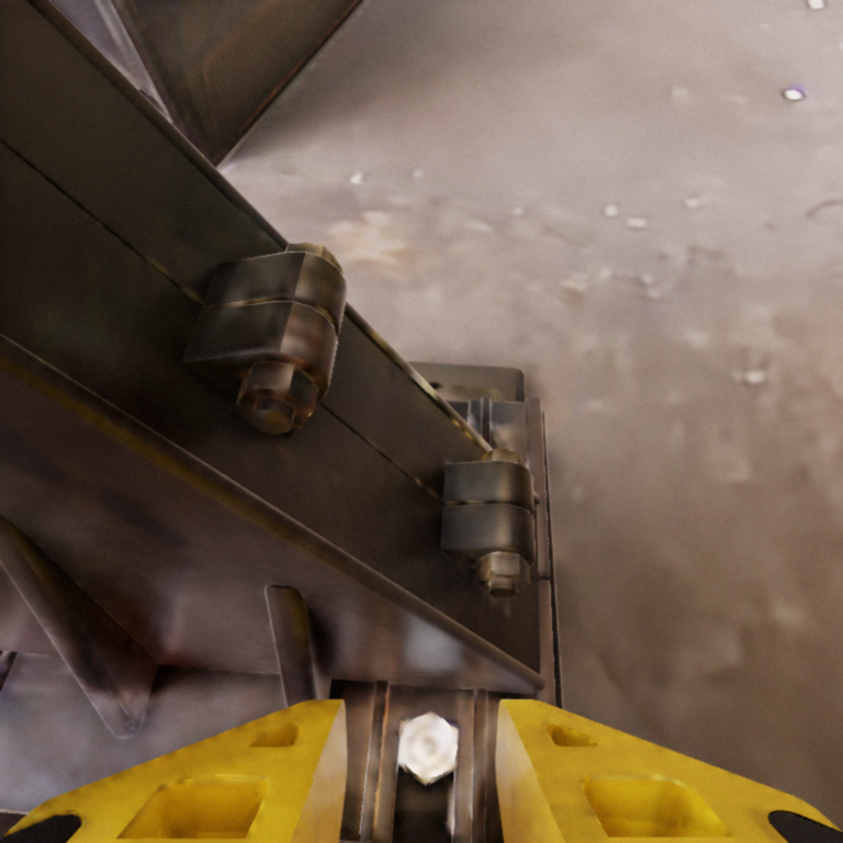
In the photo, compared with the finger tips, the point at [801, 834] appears lower.
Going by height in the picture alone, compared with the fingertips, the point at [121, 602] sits higher.
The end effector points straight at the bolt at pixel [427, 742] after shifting 0.1cm to the right and 1.9cm down.
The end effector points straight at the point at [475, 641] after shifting 0.9cm to the right and 0.4cm up.
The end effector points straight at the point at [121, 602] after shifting 4.4cm to the left and 1.4cm up.
